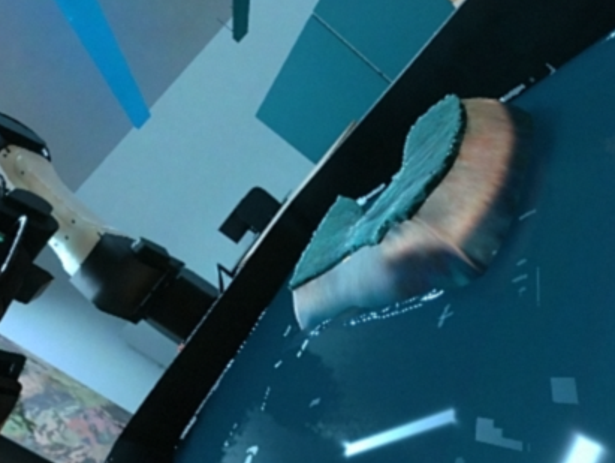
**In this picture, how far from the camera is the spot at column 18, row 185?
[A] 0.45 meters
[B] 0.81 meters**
A

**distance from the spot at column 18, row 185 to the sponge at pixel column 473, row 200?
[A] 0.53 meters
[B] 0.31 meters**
A

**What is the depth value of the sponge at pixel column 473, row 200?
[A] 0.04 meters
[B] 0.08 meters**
B

